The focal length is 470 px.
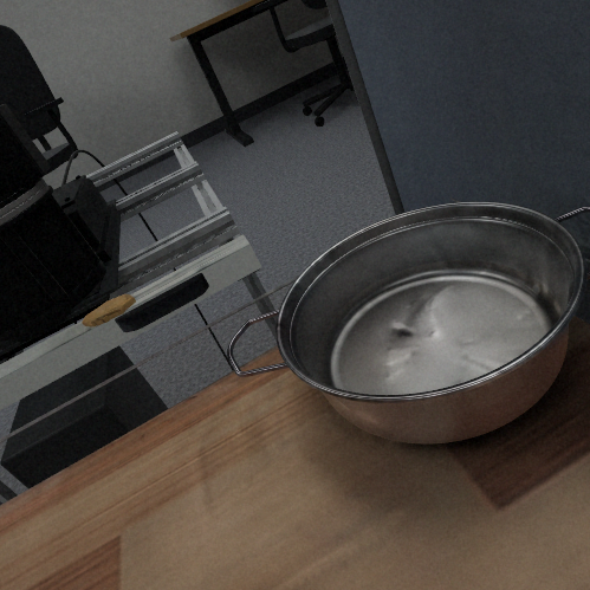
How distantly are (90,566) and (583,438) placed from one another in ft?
0.526

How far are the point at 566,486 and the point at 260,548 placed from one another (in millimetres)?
87

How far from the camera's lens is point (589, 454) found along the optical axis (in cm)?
12.9

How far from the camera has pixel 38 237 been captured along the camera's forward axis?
0.310 m

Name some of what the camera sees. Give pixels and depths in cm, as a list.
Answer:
- silver metal pot (509, 290): 18.6 cm

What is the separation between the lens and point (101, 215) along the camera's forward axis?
43.1cm

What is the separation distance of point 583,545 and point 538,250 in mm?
93

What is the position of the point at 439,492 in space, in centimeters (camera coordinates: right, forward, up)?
(4.1, 13.8, -5.5)

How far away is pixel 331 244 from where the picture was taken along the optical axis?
152.4cm

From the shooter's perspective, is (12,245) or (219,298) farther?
(219,298)

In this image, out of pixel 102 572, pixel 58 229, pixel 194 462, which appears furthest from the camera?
pixel 58 229

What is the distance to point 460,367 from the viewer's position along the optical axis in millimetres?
166

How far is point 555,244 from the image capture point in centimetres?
15.6

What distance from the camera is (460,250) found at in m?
0.199

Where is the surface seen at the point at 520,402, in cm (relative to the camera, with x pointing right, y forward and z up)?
(6.5, 13.7, -3.0)

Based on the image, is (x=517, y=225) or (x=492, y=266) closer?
(x=517, y=225)

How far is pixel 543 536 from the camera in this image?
0.120 meters
